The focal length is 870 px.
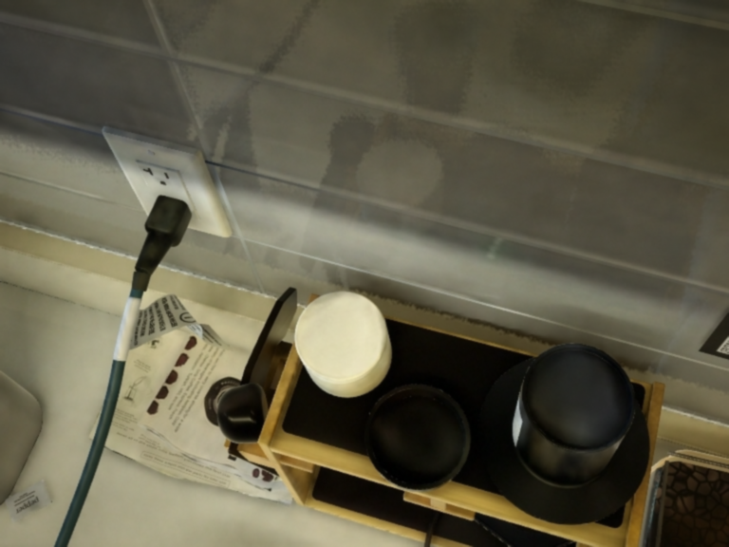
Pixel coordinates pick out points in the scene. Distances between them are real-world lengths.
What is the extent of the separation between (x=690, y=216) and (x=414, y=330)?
23.0 cm

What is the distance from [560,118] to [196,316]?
46.0 cm

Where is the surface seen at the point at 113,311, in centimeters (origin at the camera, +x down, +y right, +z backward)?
(3.7, -24.6, -85.8)

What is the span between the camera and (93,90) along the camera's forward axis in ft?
1.762

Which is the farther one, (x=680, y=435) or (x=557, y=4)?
(x=680, y=435)

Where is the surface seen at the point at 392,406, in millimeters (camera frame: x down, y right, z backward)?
(91, 19, -600)

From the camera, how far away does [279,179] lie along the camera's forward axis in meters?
0.561

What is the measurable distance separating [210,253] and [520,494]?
31.4cm

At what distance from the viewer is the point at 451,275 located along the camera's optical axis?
60.5 cm

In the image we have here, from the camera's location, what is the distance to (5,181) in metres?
0.720

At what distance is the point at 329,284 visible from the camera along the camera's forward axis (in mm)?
689

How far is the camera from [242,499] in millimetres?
777

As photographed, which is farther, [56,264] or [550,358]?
[56,264]

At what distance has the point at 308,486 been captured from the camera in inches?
29.83

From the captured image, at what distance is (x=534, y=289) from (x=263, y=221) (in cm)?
19.7

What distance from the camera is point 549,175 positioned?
0.460m

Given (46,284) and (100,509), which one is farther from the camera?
(46,284)
